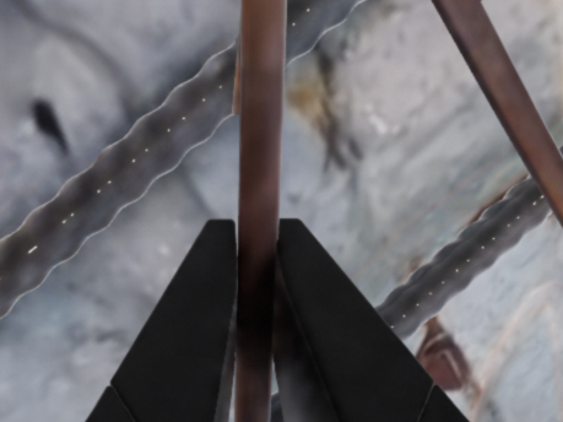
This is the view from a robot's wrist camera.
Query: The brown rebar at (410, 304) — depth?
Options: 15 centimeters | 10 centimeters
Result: 15 centimeters
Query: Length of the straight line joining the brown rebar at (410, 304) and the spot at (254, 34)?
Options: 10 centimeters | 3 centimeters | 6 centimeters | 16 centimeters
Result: 10 centimeters
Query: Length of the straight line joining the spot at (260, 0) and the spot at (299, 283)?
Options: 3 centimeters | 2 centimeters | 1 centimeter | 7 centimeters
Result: 3 centimeters
